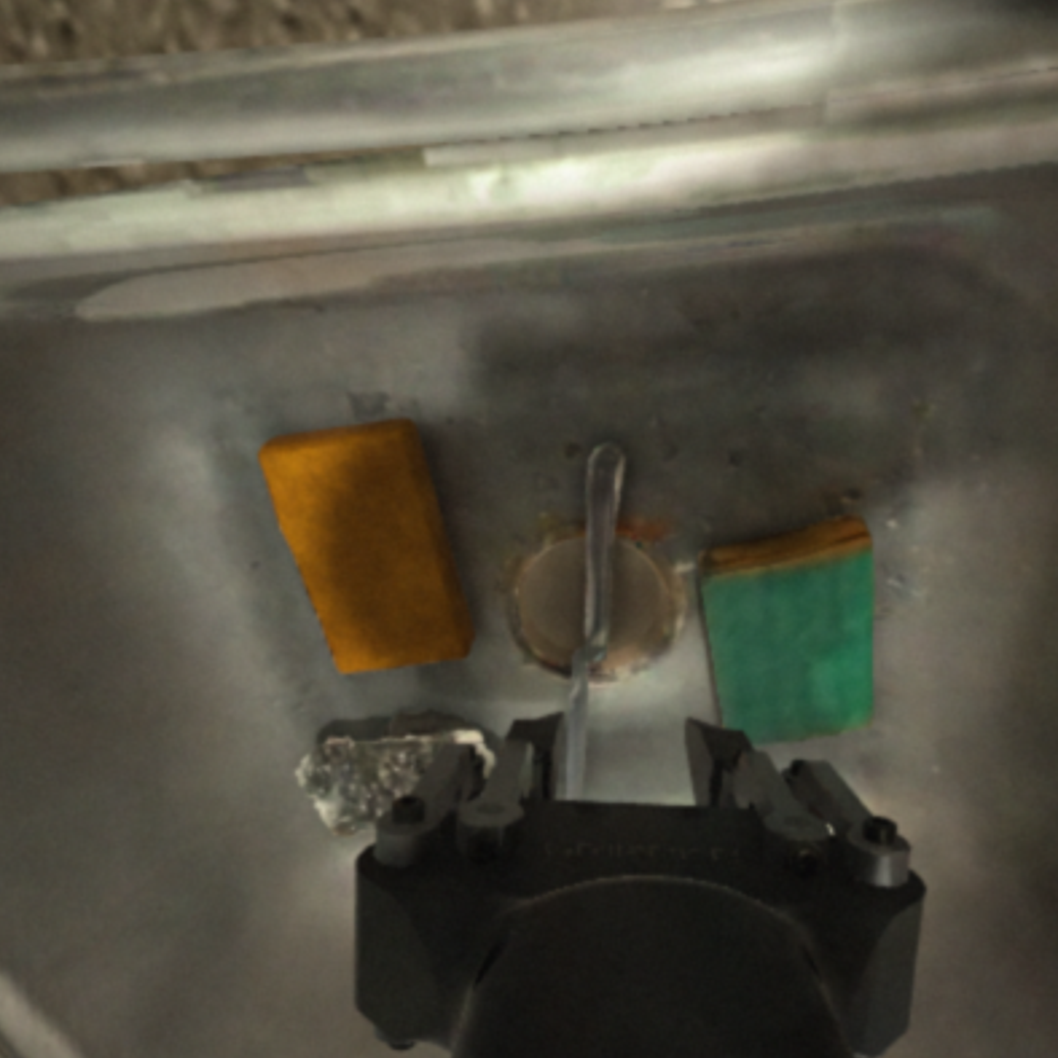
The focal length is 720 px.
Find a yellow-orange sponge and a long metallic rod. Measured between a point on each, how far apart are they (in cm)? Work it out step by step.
Yellow-orange sponge: at (345, 533), depth ≈ 30.0 cm
Long metallic rod: at (602, 500), depth ≈ 30.3 cm
Gap across the image ≈ 10.8 cm
Depth gap = 30.3 − 30.0 = 0.3 cm
Distance = √(gap across the image² + depth gap²) = √(10.8² + 0.3²) = 10.8 cm
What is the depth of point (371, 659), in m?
0.330
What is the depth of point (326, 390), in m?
0.290
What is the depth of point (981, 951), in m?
0.338
